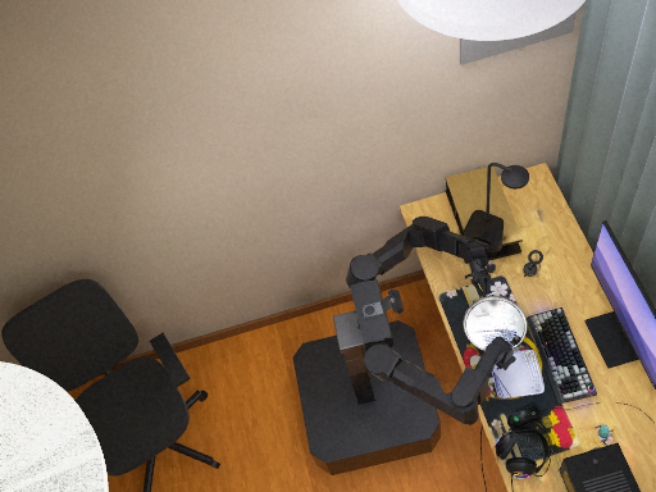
the white rectangular tray seen at (523, 386) to the round metal tray seen at (500, 314) straight line ... 0.3 meters
the keyboard seen at (551, 335) span ... 0.4 meters
viewer distance to the keyboard seen at (551, 335) ... 3.1 meters
distance from camera to the desk mat seen at (491, 406) ... 3.1 meters
